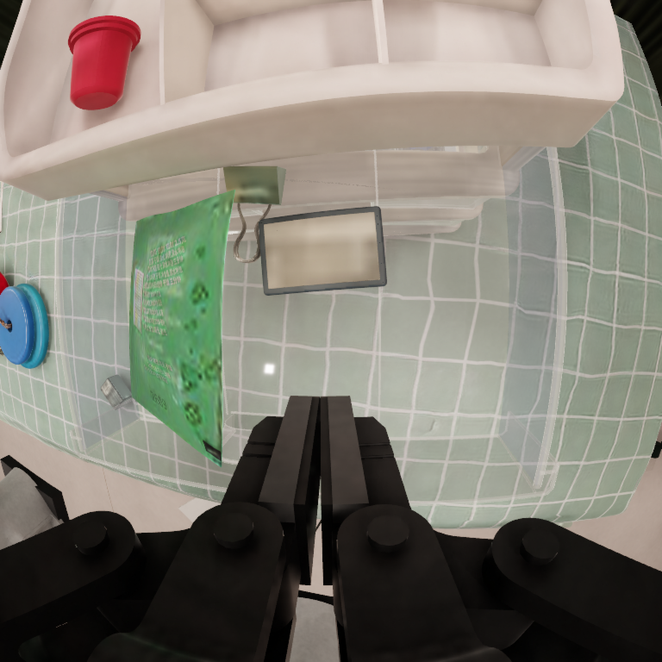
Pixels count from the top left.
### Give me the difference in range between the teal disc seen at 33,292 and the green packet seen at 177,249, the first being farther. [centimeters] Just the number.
19.8

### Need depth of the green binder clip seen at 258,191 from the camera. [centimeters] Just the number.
14.1

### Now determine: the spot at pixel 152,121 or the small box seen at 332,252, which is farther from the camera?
small box seen at 332,252

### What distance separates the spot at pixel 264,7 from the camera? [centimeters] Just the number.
7.7

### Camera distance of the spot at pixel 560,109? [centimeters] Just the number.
6.1

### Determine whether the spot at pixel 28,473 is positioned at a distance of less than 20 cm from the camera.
No.

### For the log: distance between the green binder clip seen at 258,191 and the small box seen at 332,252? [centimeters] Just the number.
4.5

